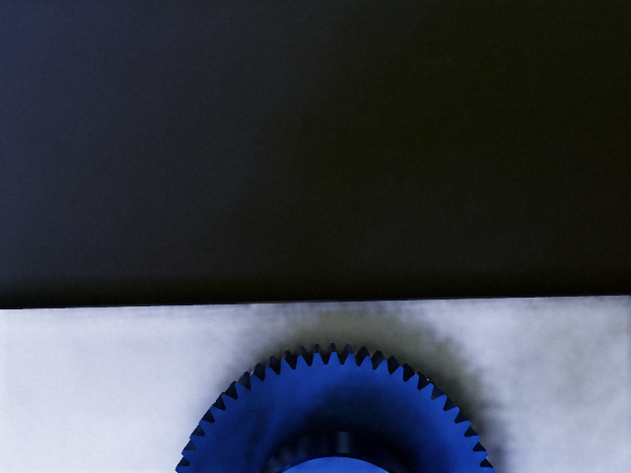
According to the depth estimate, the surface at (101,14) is one hundred twelve millimetres from the camera.
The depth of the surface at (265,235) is one hundred nine millimetres.
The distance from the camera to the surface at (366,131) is one hundred ten millimetres.
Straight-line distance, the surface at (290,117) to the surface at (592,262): seventy-five millimetres.
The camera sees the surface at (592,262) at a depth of one hundred eight millimetres.
